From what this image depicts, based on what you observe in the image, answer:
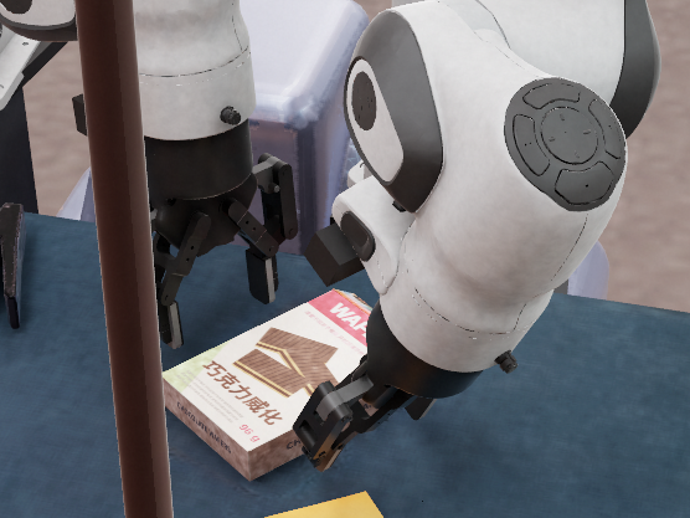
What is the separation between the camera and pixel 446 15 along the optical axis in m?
1.063

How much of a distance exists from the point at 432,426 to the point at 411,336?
0.219 meters

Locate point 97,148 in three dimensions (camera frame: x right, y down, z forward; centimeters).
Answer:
(-6.1, -2.7, 48.5)

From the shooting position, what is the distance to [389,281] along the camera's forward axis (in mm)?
1108

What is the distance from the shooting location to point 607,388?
134.4cm

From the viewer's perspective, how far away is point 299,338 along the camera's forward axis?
1347mm

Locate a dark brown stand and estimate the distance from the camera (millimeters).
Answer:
[122,137], 482 millimeters

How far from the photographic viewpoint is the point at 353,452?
1292 mm

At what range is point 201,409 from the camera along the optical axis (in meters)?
1.287

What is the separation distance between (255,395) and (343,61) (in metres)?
0.461

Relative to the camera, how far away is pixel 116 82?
473 millimetres

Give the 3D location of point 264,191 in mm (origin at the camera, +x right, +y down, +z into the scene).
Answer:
(-56, -47, 1361)

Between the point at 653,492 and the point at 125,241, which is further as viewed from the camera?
the point at 653,492

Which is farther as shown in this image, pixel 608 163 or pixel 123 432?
pixel 608 163

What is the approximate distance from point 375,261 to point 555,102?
16.8 centimetres

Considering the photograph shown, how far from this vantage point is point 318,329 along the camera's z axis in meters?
1.355

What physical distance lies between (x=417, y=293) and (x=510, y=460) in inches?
9.48

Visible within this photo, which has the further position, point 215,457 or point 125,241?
point 215,457
